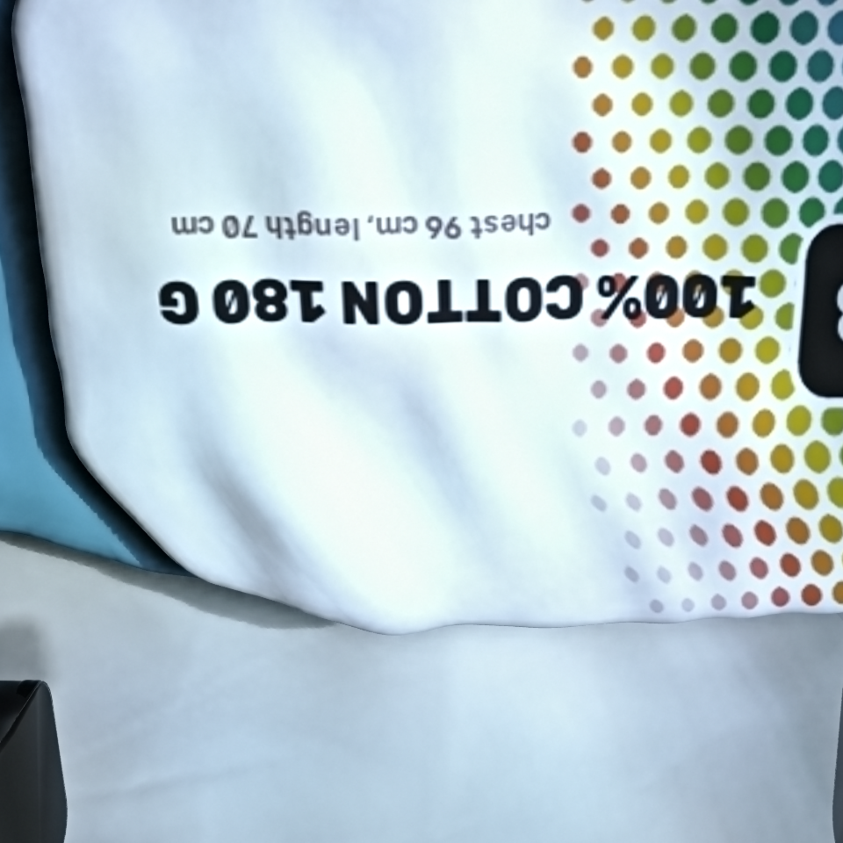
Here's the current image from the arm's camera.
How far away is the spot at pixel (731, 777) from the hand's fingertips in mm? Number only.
224
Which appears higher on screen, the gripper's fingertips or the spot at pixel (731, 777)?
the gripper's fingertips
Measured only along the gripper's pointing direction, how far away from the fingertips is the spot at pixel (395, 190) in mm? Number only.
124
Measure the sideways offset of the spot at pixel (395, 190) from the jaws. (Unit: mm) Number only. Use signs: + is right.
-17
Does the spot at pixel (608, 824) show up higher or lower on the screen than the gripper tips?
lower
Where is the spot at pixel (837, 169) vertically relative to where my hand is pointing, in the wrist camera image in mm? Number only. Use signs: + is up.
42
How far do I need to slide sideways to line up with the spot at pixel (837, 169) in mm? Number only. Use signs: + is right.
73
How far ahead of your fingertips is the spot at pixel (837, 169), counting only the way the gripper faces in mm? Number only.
126
